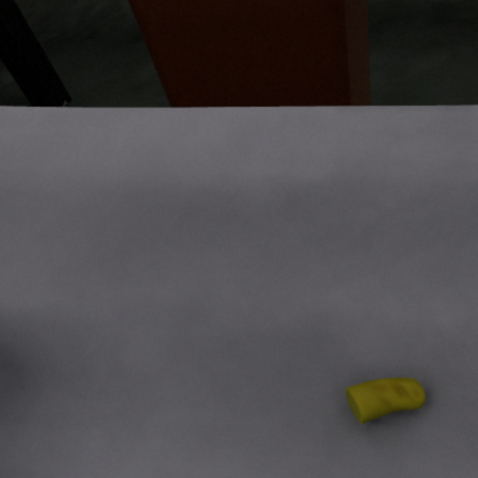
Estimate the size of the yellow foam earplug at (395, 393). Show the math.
Physical size ≈ 2.3 cm
Opposite edges: (350, 406), (422, 387)
Size in the image = √((422 − 350)² + (406 − 387)²) = 74 px
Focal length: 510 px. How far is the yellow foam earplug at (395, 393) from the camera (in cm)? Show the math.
Depth = focal length × physical size / size in the image = 510 × 2.3 / 74 = 15.9 cm
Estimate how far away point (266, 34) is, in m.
0.323
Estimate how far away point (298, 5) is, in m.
0.304
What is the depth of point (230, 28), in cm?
32.4
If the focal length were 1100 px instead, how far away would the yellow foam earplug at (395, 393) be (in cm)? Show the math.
Depth = focal length × physical size / size in the image = 1100 × 2.3 / 74 = 34.2 cm
